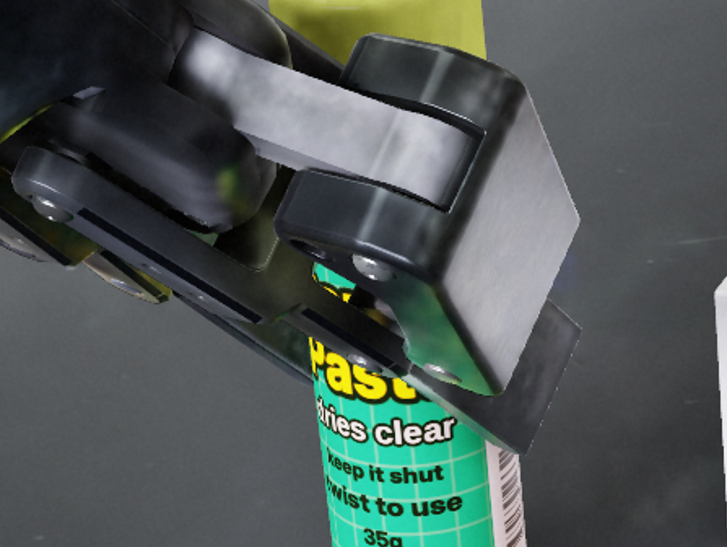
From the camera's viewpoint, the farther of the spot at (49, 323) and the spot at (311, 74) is the spot at (49, 323).
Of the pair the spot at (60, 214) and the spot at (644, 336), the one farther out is the spot at (644, 336).
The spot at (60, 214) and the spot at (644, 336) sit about 21.7 cm from each other.
